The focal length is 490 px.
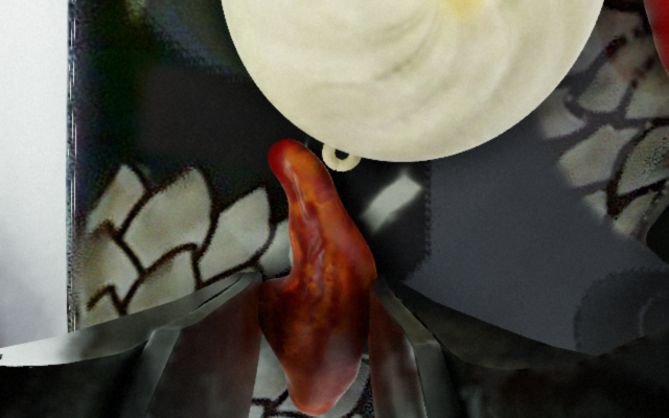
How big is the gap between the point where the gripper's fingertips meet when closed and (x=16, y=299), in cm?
8.0

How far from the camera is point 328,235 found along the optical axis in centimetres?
9.8

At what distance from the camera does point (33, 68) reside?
104 mm

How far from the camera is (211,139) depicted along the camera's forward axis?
96 millimetres

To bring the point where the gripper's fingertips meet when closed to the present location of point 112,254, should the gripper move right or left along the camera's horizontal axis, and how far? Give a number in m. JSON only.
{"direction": "left", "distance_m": 0.038}

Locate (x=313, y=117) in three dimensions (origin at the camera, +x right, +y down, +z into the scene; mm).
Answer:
(-3, -14, 74)

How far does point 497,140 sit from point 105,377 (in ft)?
0.274

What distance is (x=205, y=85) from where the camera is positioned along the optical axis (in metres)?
0.091

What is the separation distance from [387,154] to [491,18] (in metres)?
0.026

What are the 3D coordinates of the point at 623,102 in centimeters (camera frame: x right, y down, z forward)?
(5.8, -2.1, 9.8)

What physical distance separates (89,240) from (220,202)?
0.084 feet

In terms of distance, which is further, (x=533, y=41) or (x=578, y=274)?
(x=578, y=274)

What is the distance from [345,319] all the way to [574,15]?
67 millimetres

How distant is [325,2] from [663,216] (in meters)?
0.091

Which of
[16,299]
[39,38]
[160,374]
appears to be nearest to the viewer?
[160,374]

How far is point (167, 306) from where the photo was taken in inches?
2.95

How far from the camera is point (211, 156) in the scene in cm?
9.8

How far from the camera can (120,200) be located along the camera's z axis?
9.3 cm

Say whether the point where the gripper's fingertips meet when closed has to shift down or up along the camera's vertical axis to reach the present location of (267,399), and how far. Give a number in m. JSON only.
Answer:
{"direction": "down", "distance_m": 0.035}

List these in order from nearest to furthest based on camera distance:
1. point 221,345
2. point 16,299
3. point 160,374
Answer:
point 160,374, point 221,345, point 16,299

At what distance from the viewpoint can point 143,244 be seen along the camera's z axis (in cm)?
9.9

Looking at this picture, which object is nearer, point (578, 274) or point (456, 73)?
point (456, 73)

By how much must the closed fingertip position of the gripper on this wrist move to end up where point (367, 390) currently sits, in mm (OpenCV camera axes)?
(14, 34, 15)

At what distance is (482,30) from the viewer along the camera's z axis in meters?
0.061

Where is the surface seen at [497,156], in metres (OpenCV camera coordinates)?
(0.034, -0.011, 0.103)

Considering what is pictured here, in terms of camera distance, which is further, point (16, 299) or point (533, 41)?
point (16, 299)

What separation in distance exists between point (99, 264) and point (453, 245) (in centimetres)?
7.4
